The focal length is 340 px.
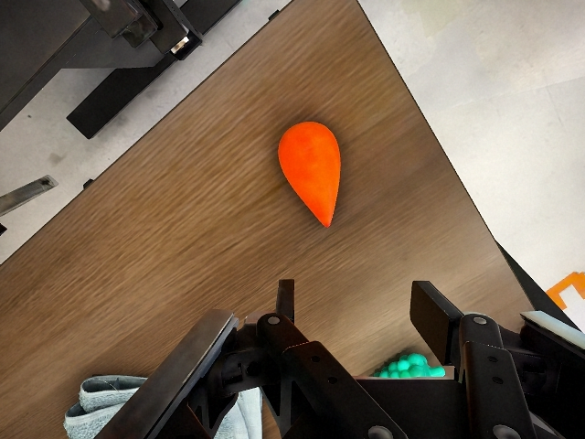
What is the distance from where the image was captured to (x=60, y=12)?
7.39 inches

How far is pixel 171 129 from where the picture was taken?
22.2 centimetres

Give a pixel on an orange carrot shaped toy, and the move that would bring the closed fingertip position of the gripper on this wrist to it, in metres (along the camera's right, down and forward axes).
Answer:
(321, 166), offset (-0.011, -0.070, 0.044)

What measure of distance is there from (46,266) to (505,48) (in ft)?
3.535

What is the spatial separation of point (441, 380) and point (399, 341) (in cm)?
24.0

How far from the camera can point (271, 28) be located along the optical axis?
0.203m

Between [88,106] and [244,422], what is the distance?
32.28 inches

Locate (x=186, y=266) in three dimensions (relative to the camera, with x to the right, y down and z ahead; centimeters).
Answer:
(-8.3, 3.7, 26.6)

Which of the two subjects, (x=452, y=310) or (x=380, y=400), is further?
(x=452, y=310)

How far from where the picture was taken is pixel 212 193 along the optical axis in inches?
9.55

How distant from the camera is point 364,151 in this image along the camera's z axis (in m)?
0.238

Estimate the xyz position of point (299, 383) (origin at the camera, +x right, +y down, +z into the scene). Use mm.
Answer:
(2, 43, 87)

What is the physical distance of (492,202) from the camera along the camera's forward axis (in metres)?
1.057

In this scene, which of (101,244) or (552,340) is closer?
(552,340)

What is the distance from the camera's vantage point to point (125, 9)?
15.1 centimetres

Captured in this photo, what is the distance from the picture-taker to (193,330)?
10.4cm

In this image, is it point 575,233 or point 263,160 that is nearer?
point 263,160
